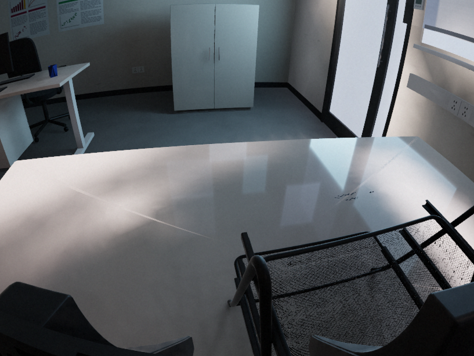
### Sideways, where's the spot at (209, 249) compared to the fingertips? Use a full sentence.
Measured left/right from the fingertips, the spot at (209, 249) sits 8.5 centimetres left.

### Distance from the jaw tips to the spot at (209, 249) along the approach axis? Use a full sentence.
Ignoring sideways offset, the spot at (209, 249) is ahead of the fingertips along the tool axis by 37.8 centimetres.

### how far forward must the claw go to be level with the spot at (165, 282)
Use a full sentence.
In the gripper's forward direction, the gap from the tips to the spot at (165, 282) measures 29.2 centimetres.

### left or right of the gripper, the spot at (165, 282)? Use a full sentence.
Relative to my fingers, the spot at (165, 282) is on my left.

